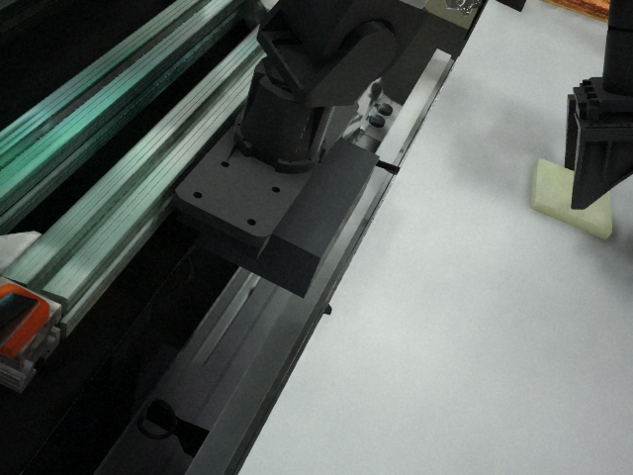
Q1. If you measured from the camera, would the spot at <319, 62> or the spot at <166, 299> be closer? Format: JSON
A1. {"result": "spot at <319, 62>"}

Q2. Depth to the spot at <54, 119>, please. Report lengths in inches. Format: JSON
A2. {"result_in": 19.8}

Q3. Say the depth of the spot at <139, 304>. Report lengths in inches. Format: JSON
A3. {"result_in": 17.8}

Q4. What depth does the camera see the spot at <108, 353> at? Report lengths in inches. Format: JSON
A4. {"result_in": 16.6}

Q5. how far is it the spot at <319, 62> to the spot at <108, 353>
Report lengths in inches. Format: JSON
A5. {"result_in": 8.7}

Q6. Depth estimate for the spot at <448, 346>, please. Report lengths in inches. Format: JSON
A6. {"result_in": 20.4}

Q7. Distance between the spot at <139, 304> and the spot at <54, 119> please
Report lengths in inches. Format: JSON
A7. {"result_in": 6.0}

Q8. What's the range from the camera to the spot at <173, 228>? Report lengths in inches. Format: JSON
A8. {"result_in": 20.0}

